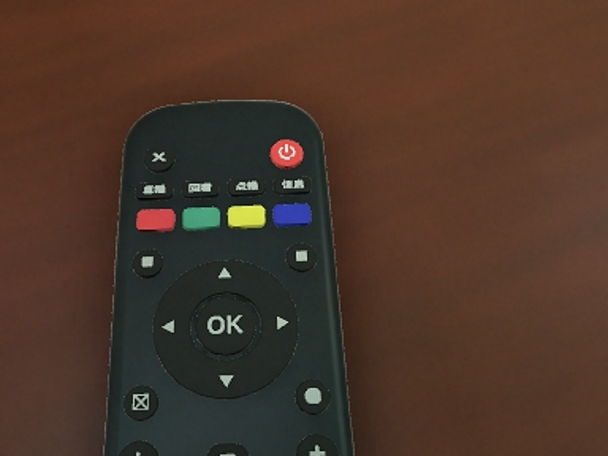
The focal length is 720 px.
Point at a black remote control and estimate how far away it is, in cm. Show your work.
Pixel: (220, 320)
Opposite edges: (114, 285), (338, 285)
Size in pixels = 338 - 114 = 224 px
True size ~ 4.2 cm
Distance = focal length * true size / size in pixels = 720 * 4.2 / 224 = 13.5 cm
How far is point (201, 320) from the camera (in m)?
0.128
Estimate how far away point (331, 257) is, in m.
0.136
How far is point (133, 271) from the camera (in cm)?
13.5
